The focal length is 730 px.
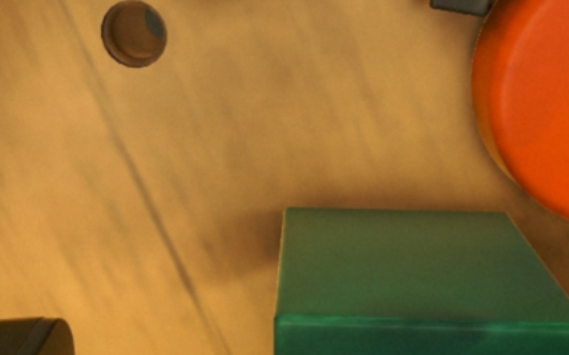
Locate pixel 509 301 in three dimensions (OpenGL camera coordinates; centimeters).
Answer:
(2.4, -1.3, -7.5)

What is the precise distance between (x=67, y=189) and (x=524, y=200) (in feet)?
0.213

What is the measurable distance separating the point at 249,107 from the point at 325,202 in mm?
17

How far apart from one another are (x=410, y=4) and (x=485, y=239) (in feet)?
0.104

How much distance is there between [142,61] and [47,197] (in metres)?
0.025

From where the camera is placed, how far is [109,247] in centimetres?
10.9

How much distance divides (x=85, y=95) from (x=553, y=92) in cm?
6.2

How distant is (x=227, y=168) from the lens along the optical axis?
0.103 meters

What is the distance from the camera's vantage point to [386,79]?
0.097 m

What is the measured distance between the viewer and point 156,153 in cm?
10.3

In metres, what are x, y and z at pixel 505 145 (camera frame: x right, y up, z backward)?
(0.028, 0.004, -0.090)

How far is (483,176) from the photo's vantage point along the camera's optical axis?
0.329 feet

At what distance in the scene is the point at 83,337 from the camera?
114 millimetres

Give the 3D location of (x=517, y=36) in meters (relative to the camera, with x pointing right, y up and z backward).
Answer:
(0.028, 0.017, -0.085)

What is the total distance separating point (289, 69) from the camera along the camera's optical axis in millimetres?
98

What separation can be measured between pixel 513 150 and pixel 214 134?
0.040 metres

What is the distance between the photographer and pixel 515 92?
0.286 feet

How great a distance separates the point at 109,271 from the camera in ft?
0.361
